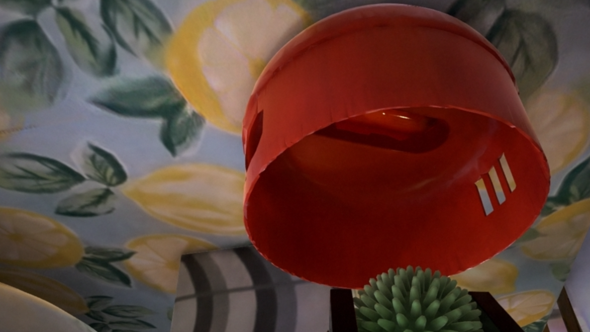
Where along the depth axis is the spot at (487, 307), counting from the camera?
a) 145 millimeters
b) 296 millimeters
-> a)
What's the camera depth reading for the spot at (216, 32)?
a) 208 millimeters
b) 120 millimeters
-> a)
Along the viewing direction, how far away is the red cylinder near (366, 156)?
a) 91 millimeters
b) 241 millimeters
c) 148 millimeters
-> b)
